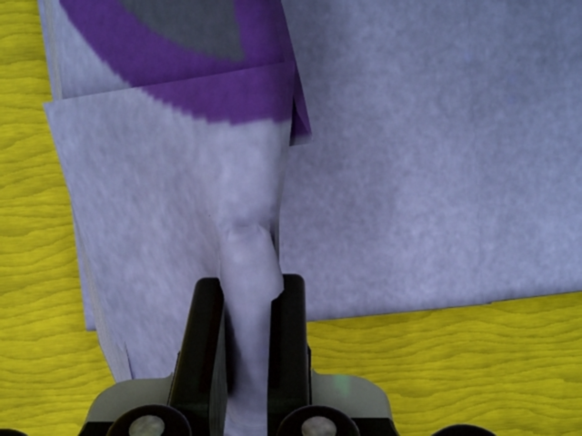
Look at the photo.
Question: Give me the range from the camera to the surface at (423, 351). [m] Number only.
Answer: 0.259

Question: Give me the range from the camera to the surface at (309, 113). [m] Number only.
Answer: 0.235

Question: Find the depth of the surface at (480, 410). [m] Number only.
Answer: 0.264

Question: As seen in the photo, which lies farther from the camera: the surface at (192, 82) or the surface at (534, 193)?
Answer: surface at (534, 193)

